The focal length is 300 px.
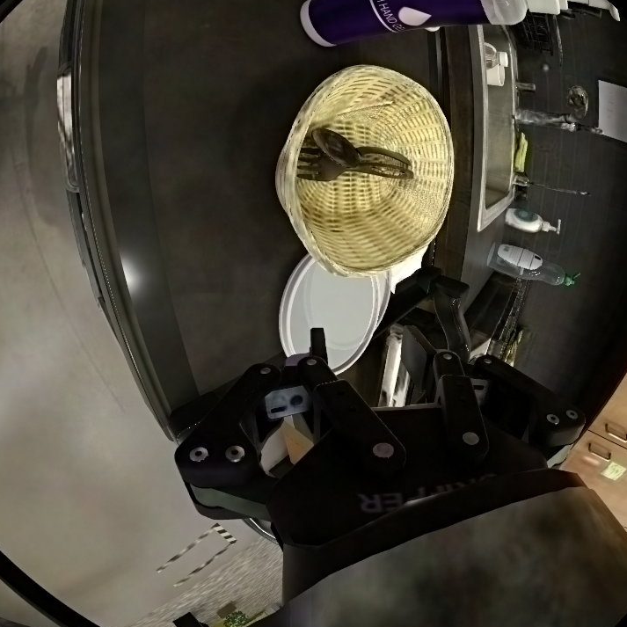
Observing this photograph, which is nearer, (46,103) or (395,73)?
(395,73)

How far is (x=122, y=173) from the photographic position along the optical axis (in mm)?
122

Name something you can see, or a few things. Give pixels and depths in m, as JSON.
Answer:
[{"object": "fork", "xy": [328, 173], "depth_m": 0.215}, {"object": "white soap pump bottle", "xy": [532, 223], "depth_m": 0.646}, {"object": "clear dish soap bottle", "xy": [500, 253], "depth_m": 0.622}]

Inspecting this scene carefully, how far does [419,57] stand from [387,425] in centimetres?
40.9

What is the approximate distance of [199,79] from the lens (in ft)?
0.42

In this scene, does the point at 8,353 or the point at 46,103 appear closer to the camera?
the point at 46,103

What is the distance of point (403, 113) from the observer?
229mm

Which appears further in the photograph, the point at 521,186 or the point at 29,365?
the point at 521,186

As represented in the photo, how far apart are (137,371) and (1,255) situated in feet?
2.82

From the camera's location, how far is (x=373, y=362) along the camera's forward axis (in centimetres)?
69.6

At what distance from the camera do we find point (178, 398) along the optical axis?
196mm

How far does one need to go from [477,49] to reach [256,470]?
1.926 feet

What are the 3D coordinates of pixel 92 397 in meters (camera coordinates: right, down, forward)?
(-0.790, 0.299, 0.847)

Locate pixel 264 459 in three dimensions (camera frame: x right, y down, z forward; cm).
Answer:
(-31.3, 93.6, 175.7)

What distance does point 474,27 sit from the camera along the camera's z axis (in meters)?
0.28

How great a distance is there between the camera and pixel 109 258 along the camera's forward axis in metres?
0.13

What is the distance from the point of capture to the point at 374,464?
0.07m

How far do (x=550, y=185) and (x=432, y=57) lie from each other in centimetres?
73.7
